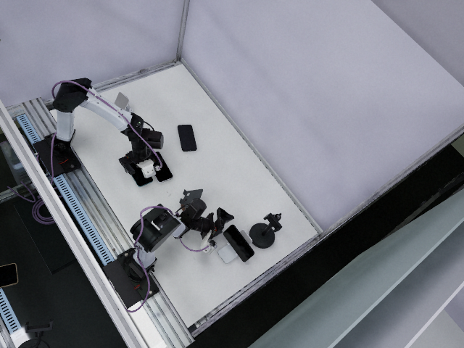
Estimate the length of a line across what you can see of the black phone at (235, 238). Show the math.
Physical size ~ 14.9 cm
Edges: (227, 228), (250, 258)
Apparent size = sqrt((250 - 227)**2 + (258 - 228)**2) = 38 px
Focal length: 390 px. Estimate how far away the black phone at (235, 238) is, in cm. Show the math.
Distance = focal length * physical size / apparent size = 390 * 14.9 / 38 = 152.9 cm
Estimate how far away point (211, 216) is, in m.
1.521
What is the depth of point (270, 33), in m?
1.505
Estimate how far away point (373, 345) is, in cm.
75.5
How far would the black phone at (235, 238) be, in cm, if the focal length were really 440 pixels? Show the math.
Distance = focal length * physical size / apparent size = 440 * 14.9 / 38 = 172.5 cm
